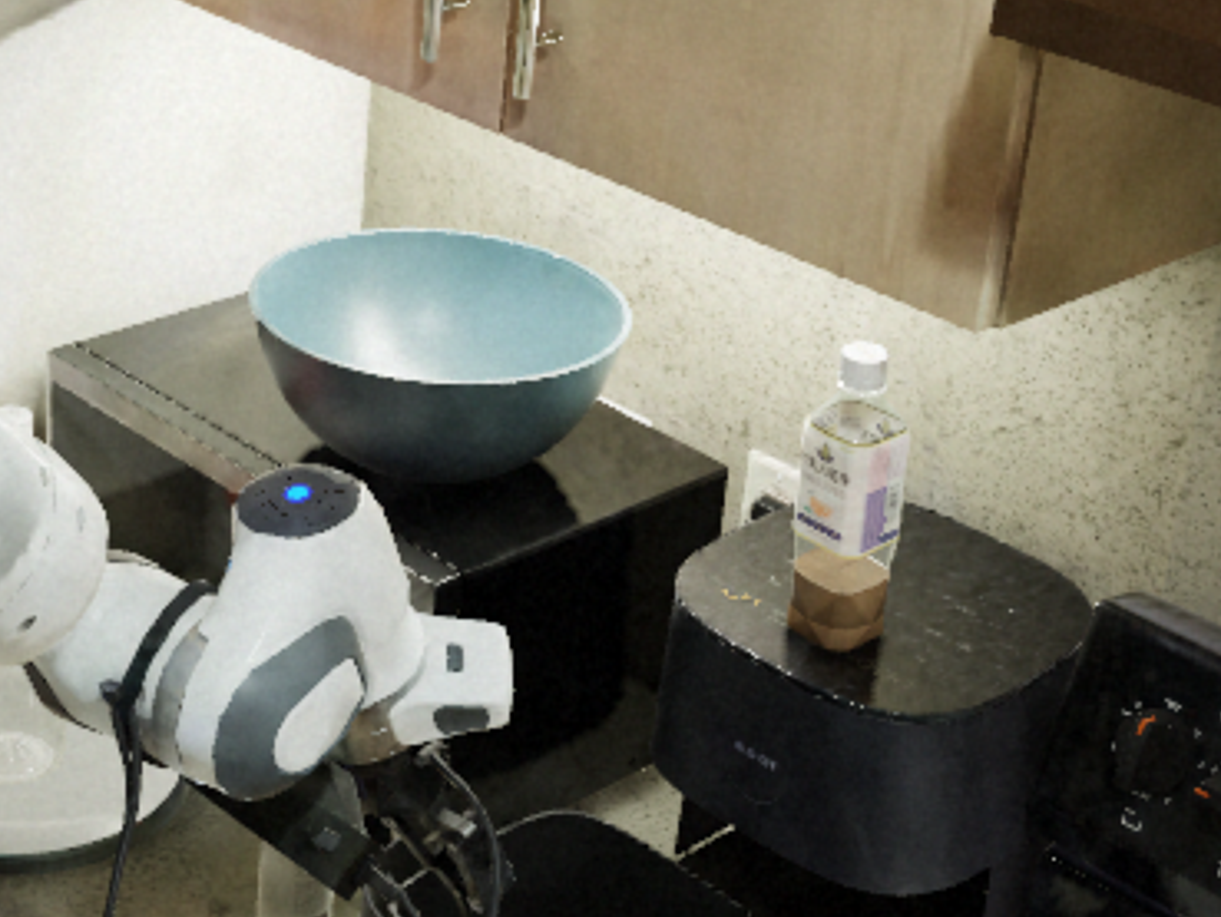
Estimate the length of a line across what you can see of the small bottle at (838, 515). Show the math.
Physical size: about 6.9 cm
Opposite edges: (794, 511), (899, 522)
Size in pixels = sqrt((899 - 794)^2 + (522 - 511)^2) = 106 px
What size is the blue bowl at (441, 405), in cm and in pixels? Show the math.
Physical size: about 26.1 cm
Opposite edges: (265, 355), (617, 355)
Size in pixels = 617 - 265 = 352 px
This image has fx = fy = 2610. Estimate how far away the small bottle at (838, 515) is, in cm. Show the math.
Depth = focal length * physical size / size in pixels = 2610 * 6.9 / 106 = 169.9 cm
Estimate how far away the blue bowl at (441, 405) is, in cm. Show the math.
Depth = focal length * physical size / size in pixels = 2610 * 26.1 / 352 = 193.5 cm
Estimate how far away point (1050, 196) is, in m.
1.55
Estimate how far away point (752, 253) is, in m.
2.07
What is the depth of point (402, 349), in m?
2.13
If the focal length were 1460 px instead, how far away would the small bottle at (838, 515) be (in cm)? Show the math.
Depth = focal length * physical size / size in pixels = 1460 * 6.9 / 106 = 95.0 cm
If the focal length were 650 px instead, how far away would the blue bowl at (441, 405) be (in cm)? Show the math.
Depth = focal length * physical size / size in pixels = 650 * 26.1 / 352 = 48.2 cm
